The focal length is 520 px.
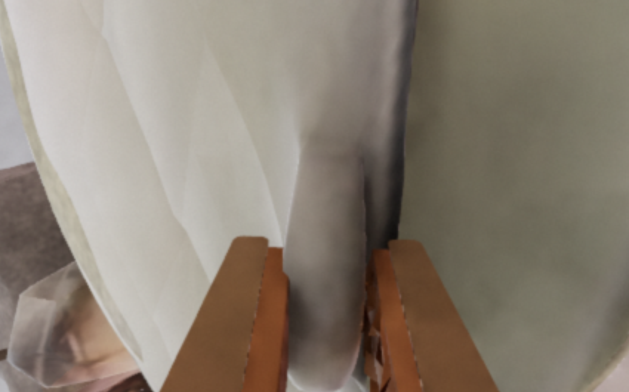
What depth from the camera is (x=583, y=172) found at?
0.093 m

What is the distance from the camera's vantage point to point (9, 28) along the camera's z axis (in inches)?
13.35

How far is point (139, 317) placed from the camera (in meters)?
0.296

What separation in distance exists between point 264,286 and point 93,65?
0.221 meters

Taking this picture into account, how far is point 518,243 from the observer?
10.7cm

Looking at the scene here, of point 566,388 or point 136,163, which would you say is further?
point 136,163

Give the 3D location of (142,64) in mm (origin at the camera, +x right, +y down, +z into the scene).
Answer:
(-58, -45, 179)

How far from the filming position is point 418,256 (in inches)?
2.45

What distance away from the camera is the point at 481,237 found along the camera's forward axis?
0.114 meters

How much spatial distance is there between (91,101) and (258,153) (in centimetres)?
19.2

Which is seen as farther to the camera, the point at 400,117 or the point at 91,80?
the point at 91,80

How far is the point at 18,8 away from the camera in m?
0.306

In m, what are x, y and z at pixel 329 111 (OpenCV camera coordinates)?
(0.002, -0.011, 0.066)

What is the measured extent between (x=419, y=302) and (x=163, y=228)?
183 millimetres

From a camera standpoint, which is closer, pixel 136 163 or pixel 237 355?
pixel 237 355

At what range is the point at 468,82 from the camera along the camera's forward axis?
0.347 feet

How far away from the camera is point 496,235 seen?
110mm

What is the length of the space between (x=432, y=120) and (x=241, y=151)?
43mm

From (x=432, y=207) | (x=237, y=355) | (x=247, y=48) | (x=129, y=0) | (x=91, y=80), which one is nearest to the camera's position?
(x=237, y=355)

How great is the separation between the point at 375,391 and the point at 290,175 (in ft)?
0.107

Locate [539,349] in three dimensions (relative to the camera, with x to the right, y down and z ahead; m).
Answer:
(0.048, 0.033, 0.110)

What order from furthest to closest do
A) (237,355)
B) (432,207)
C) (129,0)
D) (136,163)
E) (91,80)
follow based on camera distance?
(91,80), (136,163), (129,0), (432,207), (237,355)
